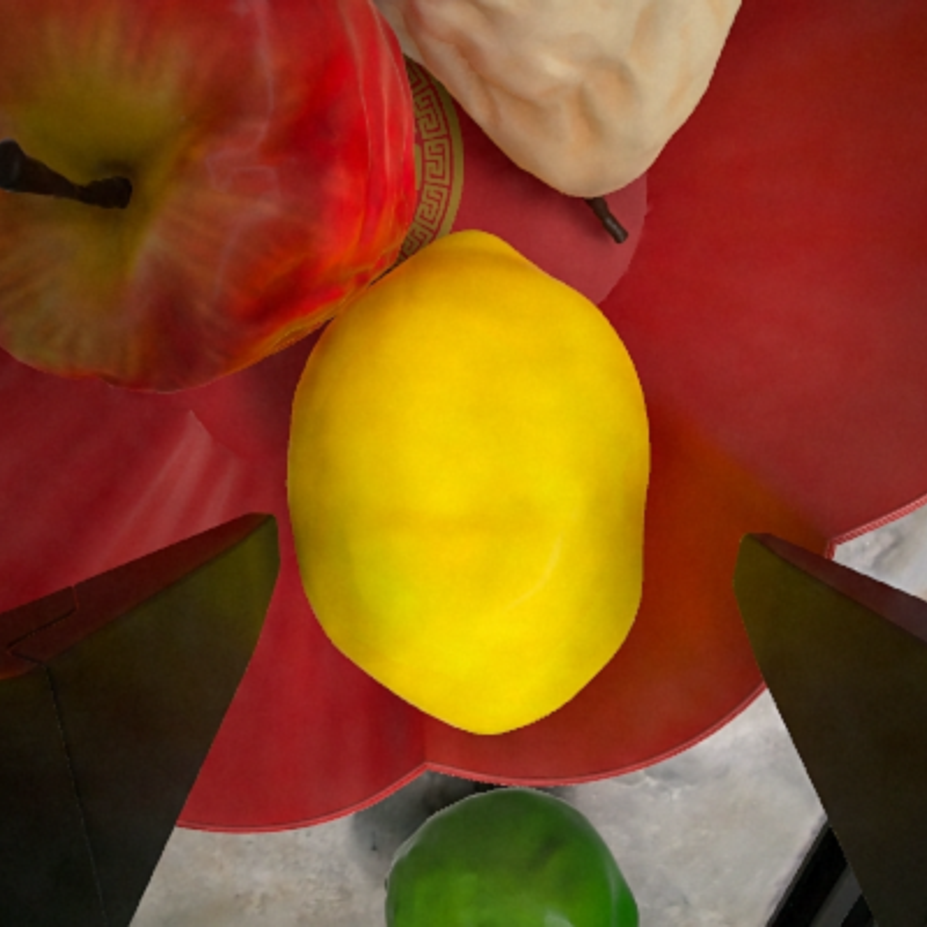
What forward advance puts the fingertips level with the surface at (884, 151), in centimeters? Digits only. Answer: 3.0
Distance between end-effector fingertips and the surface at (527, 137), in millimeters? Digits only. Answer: 69
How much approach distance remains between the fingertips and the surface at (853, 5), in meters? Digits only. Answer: 0.029
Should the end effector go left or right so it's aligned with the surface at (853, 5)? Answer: right
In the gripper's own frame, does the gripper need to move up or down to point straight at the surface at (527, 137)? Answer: up
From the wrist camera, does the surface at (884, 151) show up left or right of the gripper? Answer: right
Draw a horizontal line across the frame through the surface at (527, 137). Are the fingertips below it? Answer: yes
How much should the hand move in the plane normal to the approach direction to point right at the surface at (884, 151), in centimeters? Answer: 6.4 to the right and 6.1 up
